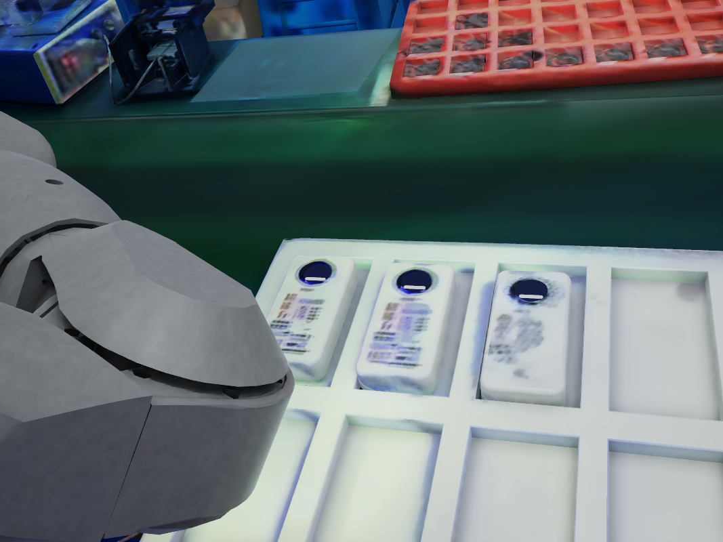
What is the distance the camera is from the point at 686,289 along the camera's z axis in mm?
724

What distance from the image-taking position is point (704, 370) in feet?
2.14

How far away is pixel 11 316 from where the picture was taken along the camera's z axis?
0.878 ft

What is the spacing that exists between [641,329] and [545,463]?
0.563 feet

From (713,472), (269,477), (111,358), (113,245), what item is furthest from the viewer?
(269,477)

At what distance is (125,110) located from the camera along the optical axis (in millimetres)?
1244

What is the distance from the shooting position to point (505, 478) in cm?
60.6

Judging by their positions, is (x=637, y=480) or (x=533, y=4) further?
(x=533, y=4)

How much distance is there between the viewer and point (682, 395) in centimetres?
63.7

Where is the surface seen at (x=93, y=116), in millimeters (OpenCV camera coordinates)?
(-440, -254, 1249)

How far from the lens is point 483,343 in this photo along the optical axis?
696 millimetres

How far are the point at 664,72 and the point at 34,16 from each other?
3.333 feet

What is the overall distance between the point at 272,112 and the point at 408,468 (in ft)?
2.26

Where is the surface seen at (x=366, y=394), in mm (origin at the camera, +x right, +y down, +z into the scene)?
(4, 109, 674)

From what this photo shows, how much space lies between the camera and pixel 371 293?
770 millimetres

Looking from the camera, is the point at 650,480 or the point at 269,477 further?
the point at 269,477

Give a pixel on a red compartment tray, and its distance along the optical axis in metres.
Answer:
[569,31], 1.156 metres

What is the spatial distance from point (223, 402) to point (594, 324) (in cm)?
46.8
